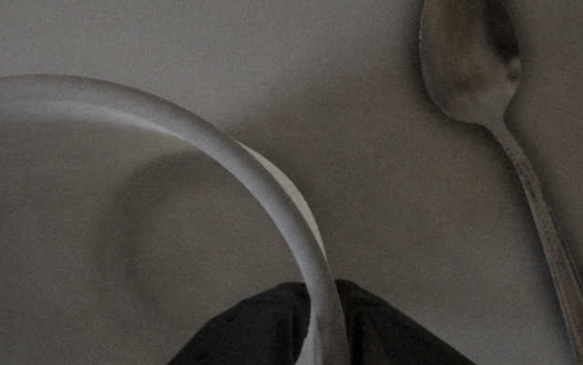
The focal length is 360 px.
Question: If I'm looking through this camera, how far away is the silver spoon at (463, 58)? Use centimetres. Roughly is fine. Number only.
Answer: 12

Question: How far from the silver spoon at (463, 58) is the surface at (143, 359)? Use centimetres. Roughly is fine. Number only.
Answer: 15

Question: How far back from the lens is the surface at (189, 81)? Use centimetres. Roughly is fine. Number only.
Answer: 14

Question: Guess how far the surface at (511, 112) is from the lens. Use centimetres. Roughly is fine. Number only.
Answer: 13

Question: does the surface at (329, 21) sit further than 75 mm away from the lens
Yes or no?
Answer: Yes

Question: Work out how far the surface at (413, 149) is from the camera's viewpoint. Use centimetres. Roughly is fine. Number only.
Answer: 13

